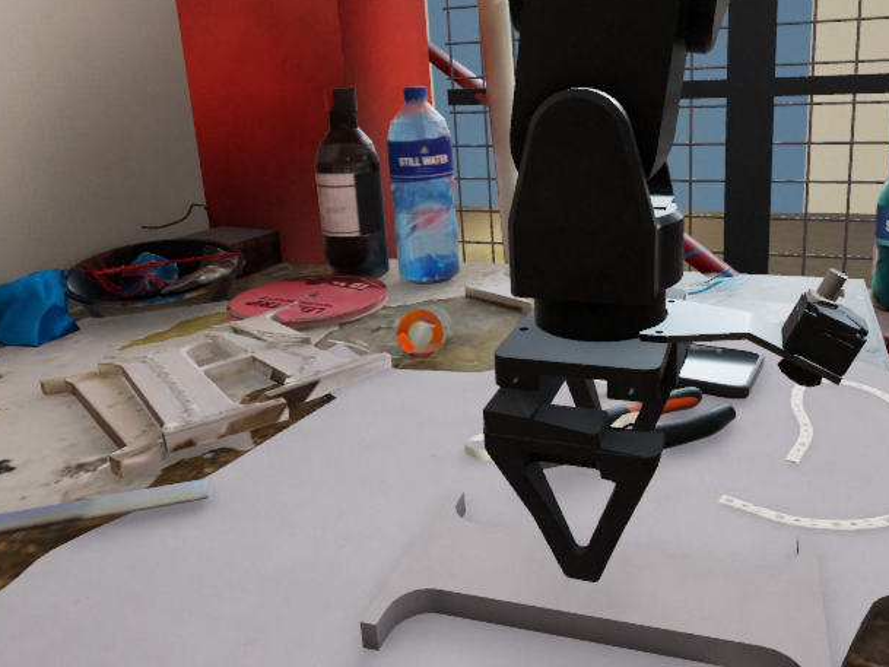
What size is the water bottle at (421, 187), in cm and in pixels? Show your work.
Real size ≈ 22.6 cm
Edges: (416, 100), (428, 284)
Apparent size = sqrt((428 - 416)^2 + (284 - 100)^2) = 184 px
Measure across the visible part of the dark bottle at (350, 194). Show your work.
Real size ≈ 8.0 cm
Edges: (318, 198), (382, 192)
Apparent size = sqrt((382 - 318)^2 + (198 - 192)^2) = 64 px
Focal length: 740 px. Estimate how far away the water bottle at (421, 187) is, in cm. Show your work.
Depth = focal length * real size / apparent size = 740 * 22.6 / 184 = 90.9 cm
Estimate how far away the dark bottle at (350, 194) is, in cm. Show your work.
Depth = focal length * real size / apparent size = 740 * 8.0 / 64 = 92.5 cm
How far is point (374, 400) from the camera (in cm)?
59.3
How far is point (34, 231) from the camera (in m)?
0.852
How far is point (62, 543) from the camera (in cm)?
43.9
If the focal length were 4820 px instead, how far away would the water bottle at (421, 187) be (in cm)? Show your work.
Depth = focal length * real size / apparent size = 4820 * 22.6 / 184 = 592.0 cm
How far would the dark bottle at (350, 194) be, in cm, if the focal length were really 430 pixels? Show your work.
Depth = focal length * real size / apparent size = 430 * 8.0 / 64 = 53.8 cm
